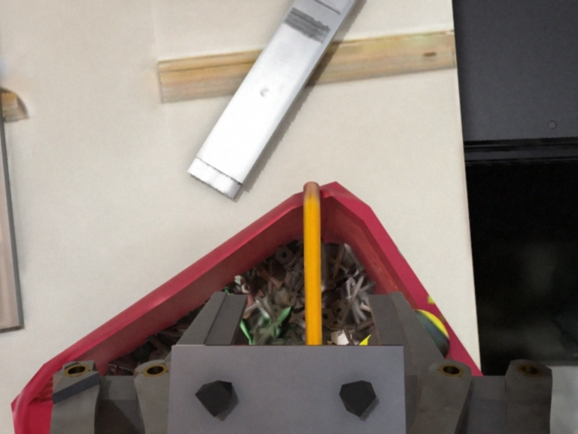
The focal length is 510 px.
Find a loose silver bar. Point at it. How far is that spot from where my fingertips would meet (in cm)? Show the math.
Where the fingertips would meet: pixel (308, 319), depth ~ 19.1 cm
Loose silver bar: pixel (301, 57), depth ~ 30.8 cm
Forward = object depth - fingertip depth = 30.8 - 19.1 = 11.7 cm
Right of the fingertips ~ -0.6 cm
Down from the fingertips ~ -13.5 cm
Distance = sqrt(forward**2 + right**2 + down**2) = sqrt(11.7**2 + (-0.6)**2 + (-13.5)**2) = 17.9 cm
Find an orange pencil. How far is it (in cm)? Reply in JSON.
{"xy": [313, 244], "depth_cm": 22.8}
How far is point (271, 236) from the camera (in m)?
0.25
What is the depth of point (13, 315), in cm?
29.4
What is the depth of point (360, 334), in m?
0.26
